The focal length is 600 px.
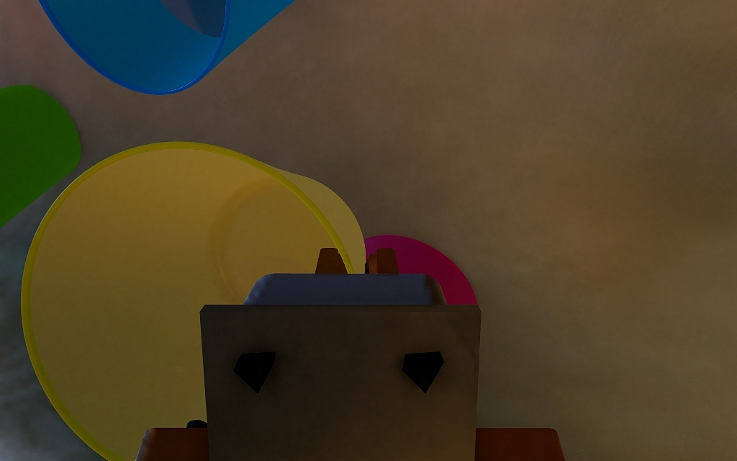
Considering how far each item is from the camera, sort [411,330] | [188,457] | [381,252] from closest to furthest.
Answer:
[411,330] → [188,457] → [381,252]

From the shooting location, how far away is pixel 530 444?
0.090 metres

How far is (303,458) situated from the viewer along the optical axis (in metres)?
0.061

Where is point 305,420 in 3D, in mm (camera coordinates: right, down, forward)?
(-6, 19, 60)

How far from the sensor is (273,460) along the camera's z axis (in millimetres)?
61

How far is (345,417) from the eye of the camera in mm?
60

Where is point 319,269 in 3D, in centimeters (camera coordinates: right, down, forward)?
(-1.1, 0.9, 14.0)

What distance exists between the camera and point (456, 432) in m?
0.060

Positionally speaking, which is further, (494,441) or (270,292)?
(494,441)

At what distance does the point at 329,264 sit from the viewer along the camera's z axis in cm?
14.2

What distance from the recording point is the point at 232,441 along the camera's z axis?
0.199 feet

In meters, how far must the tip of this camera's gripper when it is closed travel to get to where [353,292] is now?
0.082

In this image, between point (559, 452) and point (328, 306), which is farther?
point (559, 452)

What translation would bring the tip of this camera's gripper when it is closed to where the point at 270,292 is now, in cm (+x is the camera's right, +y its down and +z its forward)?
(-0.8, -0.3, -8.2)

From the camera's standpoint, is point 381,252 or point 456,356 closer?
point 456,356

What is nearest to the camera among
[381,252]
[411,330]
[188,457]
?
[411,330]

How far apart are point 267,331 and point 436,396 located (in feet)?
0.059

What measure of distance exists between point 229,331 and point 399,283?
0.071ft

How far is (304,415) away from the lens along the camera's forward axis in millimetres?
60

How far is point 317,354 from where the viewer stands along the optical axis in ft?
0.192

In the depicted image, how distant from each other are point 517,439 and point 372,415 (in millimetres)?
40

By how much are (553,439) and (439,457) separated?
0.037m

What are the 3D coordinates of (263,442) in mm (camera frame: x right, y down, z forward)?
(-11, 21, 61)

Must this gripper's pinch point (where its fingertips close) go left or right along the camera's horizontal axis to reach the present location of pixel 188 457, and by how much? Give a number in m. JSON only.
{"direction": "left", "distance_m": 0.024}
